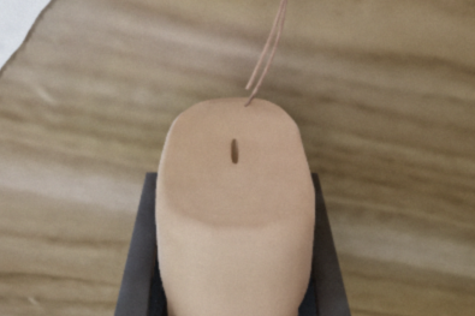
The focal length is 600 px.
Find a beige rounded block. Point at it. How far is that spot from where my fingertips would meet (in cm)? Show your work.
Where the fingertips would meet: at (231, 207), depth ~ 13.3 cm
Beige rounded block: at (239, 201), depth ~ 10.1 cm
Ahead = object depth - fingertip depth = 10.1 - 13.3 = -3.2 cm
Right of the fingertips ~ 0.1 cm
Down from the fingertips ~ -0.4 cm
Straight-line distance = sqrt(ahead**2 + right**2 + down**2) = sqrt((-3.2)**2 + 0.1**2 + (-0.4)**2) = 3.2 cm
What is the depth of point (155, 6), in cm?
16.2
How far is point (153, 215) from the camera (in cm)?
11.7
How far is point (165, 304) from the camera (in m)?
0.104
